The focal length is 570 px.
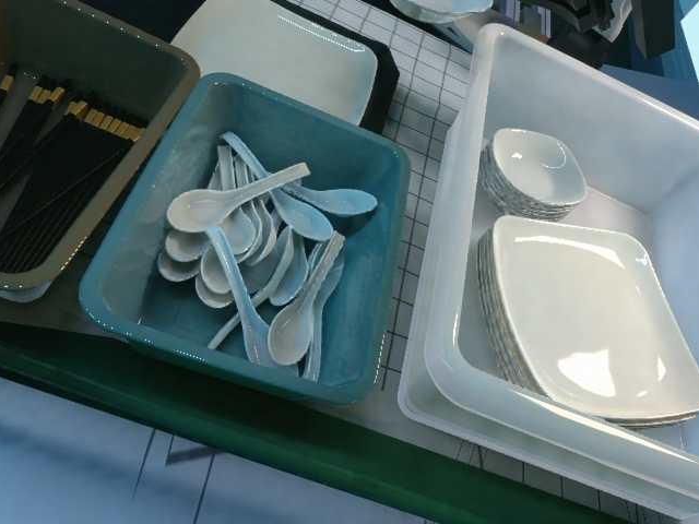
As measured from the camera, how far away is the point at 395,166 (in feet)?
1.935

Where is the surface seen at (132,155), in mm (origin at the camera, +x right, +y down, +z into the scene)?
(-180, -88, 476)

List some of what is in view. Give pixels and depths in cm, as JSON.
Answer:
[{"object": "white spoon", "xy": [208, 209], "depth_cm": 54.4}, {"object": "brown bin", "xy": [138, 69], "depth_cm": 57.4}]

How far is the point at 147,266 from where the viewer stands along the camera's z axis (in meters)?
0.490

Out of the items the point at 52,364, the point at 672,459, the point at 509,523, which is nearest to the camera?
the point at 672,459

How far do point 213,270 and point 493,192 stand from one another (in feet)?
1.204

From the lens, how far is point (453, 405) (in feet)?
1.579

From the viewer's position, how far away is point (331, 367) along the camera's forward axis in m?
0.494

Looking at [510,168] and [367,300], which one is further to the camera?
[510,168]

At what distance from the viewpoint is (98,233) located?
0.530 meters

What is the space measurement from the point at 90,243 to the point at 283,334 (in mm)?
194

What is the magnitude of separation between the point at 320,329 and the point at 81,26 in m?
0.373

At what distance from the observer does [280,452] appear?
464 millimetres

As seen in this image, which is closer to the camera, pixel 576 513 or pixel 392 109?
pixel 576 513

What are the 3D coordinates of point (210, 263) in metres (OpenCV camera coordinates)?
(-0.127, 0.001, 0.521)

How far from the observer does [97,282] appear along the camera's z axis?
405 mm

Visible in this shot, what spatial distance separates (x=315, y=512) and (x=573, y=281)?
39.0cm

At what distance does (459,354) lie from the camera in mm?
405
